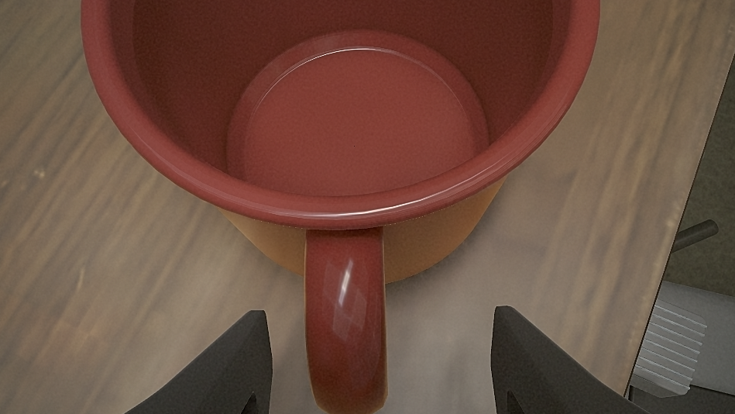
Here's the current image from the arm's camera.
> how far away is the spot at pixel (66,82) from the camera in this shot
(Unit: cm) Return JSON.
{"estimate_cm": 20.0}
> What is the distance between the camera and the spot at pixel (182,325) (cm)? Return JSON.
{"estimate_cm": 17.3}
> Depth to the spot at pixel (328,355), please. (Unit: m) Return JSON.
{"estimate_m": 0.102}
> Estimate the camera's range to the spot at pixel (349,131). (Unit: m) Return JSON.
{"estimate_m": 0.184}
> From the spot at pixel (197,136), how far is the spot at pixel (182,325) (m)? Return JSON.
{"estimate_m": 0.055}
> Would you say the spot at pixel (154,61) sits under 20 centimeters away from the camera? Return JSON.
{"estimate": true}
